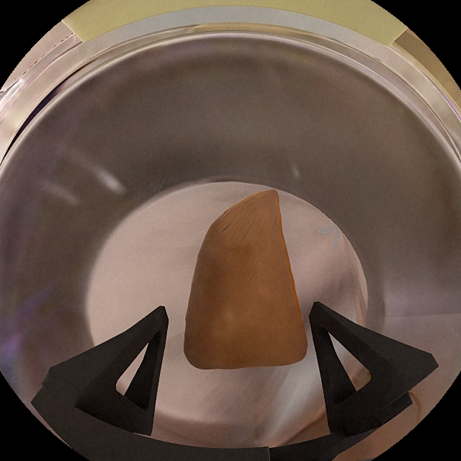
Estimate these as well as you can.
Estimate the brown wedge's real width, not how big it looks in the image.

The real-world width of the brown wedge is close to 54 mm.

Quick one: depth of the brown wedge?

The brown wedge sits 92 mm from the camera.

